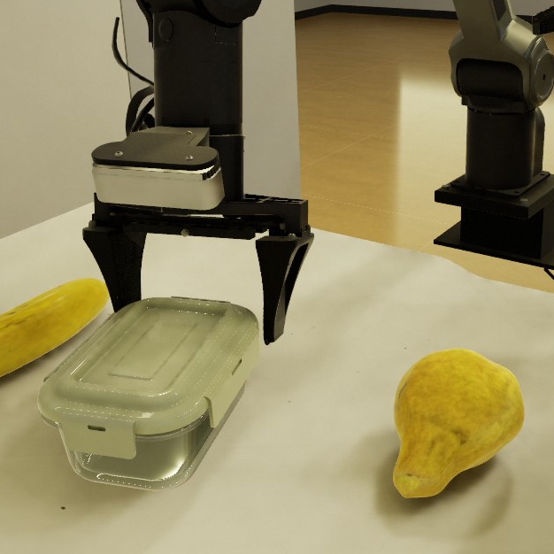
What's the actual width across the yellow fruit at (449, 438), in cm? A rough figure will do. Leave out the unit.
7
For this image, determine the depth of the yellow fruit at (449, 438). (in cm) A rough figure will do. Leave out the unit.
45
